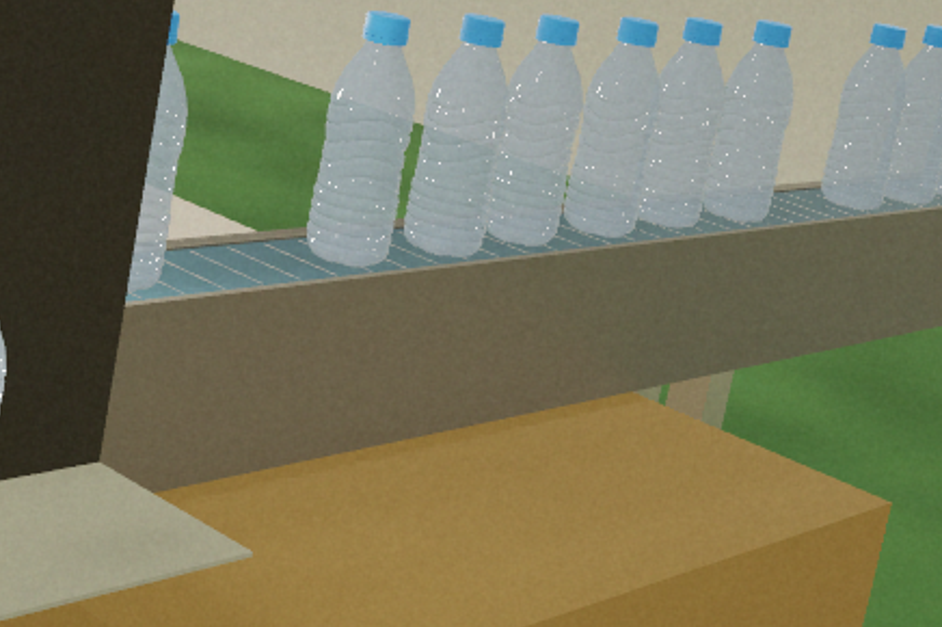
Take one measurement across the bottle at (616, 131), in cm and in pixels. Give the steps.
Actual size: about 18.8 cm
Edges: (596, 234), (640, 17)
Apparent size = sqrt((640 - 596)^2 + (234 - 17)^2) = 221 px
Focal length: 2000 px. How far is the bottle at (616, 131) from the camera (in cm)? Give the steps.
Distance from the camera = focal length * actual size / apparent size = 2000 * 18.8 / 221 = 170.1 cm
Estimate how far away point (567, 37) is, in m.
1.604
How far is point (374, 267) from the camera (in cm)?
148.9
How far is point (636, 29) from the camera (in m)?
1.682
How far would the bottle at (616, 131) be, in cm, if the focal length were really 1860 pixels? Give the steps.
Distance from the camera = focal length * actual size / apparent size = 1860 * 18.8 / 221 = 158.2 cm
